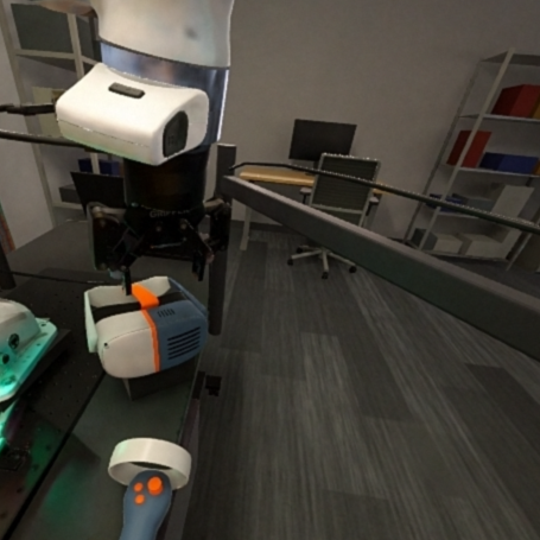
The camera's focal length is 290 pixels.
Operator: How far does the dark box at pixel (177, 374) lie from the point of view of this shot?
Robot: That's 43.0 cm.
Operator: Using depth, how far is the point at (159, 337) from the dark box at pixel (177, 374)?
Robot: 10.4 cm
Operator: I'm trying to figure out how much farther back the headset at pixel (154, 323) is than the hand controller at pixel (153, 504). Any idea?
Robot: Just about 11.2 cm.
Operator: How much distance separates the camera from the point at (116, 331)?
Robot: Approximately 33.8 cm.
